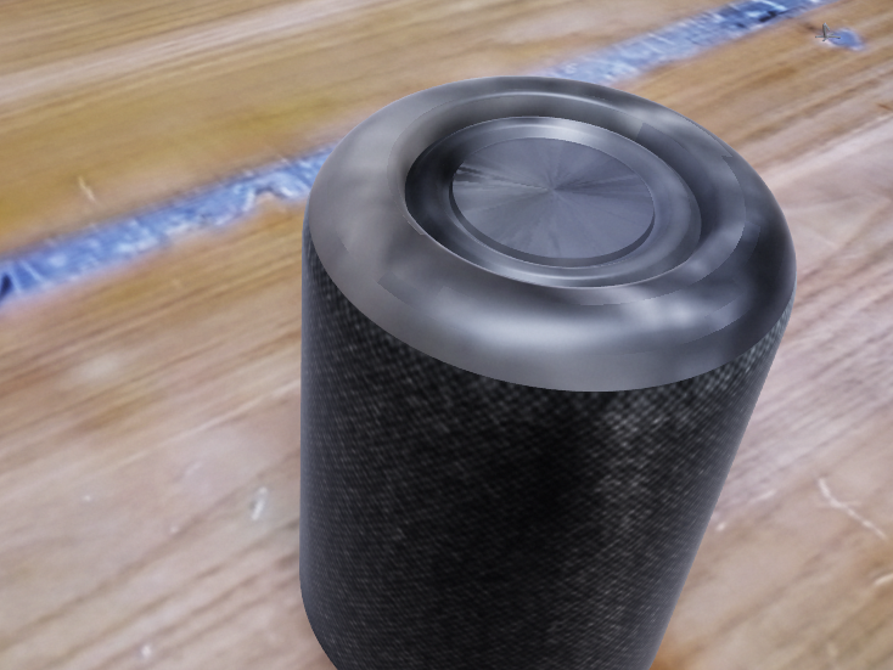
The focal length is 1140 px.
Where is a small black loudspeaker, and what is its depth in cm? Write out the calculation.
Position in the image: (461, 476)
Opposite edges: (300, 371), (767, 375)
Size in pixels = √((767 − 300)² + (375 − 371)²) = 467 px
Real size ≈ 7.1 cm
Distance from the camera = focal length × real size ÷ size in pixels = 1140 × 7.1 ÷ 467 = 17.3 cm
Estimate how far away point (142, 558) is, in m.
0.246
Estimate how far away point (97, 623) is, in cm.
23.4
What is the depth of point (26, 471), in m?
0.263
